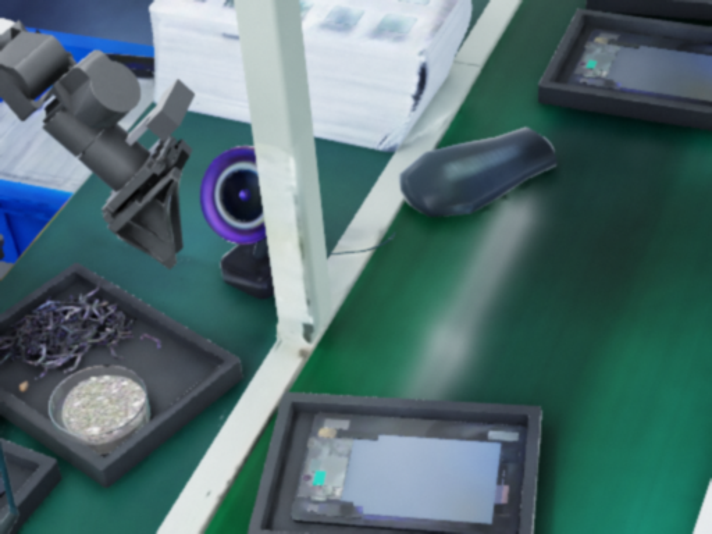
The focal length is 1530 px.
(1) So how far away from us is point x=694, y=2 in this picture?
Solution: 7.6 feet
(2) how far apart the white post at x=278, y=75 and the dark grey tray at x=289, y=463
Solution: 1.4 feet
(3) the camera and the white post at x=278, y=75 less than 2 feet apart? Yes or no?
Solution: No
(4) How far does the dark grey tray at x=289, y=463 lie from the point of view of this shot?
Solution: 5.5 feet
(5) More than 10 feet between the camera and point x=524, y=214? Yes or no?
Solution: No
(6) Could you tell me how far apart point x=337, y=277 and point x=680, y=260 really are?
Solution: 1.4 feet
